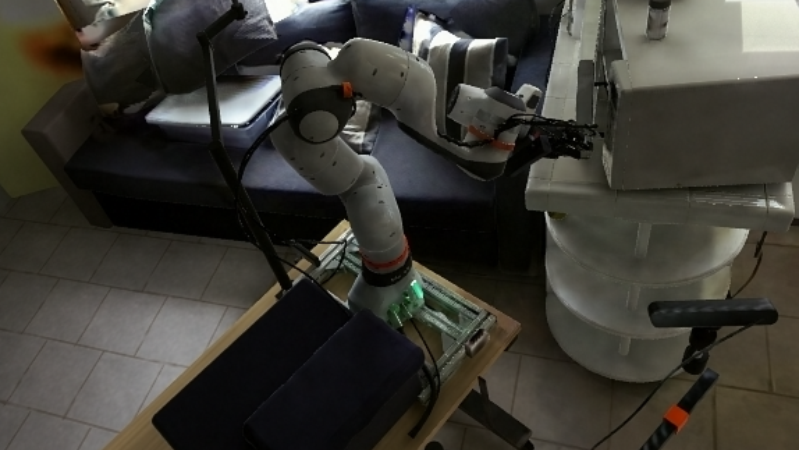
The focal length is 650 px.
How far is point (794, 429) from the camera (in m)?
1.98
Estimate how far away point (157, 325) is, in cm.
275.5
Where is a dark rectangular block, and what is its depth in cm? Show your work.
Location: (350, 386)
Endpoints: (303, 365), (365, 427)
Apparent size = √((365 − 303)² + (427 − 365)²) = 88 px
True size ≈ 19.2 cm
Distance = focal length × true size ÷ apparent size = 650 × 19.2 ÷ 88 = 141.8 cm
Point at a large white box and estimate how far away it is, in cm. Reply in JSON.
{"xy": [737, 61], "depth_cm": 128.2}
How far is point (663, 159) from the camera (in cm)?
142.2
